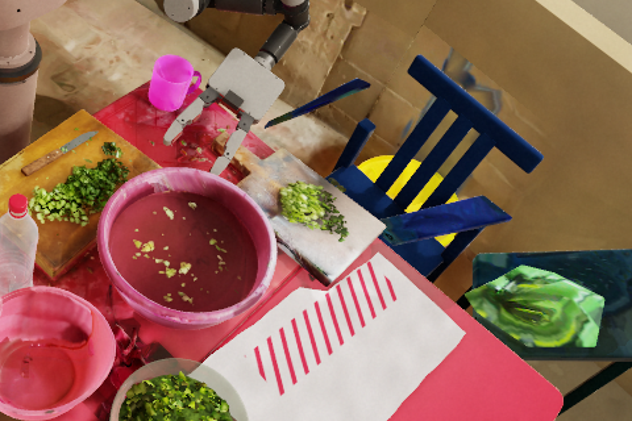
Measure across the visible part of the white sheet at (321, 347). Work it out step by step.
Actual size ~ 30.7 cm
Opposite edges: (276, 305), (392, 415)
Size in pixels = sqrt((392 - 276)**2 + (415 - 305)**2) = 160 px
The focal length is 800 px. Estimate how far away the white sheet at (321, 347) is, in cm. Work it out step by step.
Depth = focal length * actual size / size in pixels = 800 * 30.7 / 160 = 153.5 cm
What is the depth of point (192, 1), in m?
1.746
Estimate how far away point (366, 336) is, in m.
1.654
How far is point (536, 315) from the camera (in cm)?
208.3
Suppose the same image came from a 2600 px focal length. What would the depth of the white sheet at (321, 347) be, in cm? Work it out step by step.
Depth = focal length * actual size / size in pixels = 2600 * 30.7 / 160 = 498.9 cm
